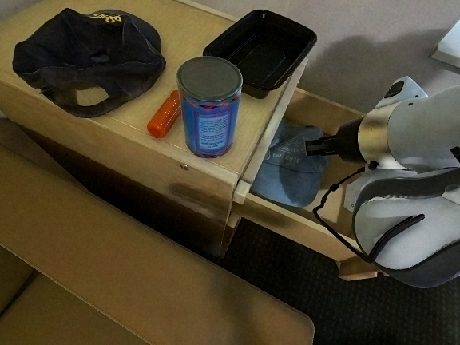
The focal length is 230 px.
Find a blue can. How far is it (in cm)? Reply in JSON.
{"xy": [216, 98], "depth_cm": 24.1}
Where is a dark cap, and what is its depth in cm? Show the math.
Location: (85, 54)
Edge pixels: (57, 14), (124, 102)
Size in the image = √((124 - 57)² + (102 - 14)²) = 111 px
Real size ≈ 16.9 cm
Distance from the camera = focal length × real size / size in the image = 230 × 16.9 / 111 = 35.0 cm
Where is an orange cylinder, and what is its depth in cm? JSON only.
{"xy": [158, 128], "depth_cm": 31.9}
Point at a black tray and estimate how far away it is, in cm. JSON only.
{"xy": [259, 65], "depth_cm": 45.1}
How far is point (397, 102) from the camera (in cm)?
29.1
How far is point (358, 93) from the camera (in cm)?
63.5
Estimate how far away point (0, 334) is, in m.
0.443
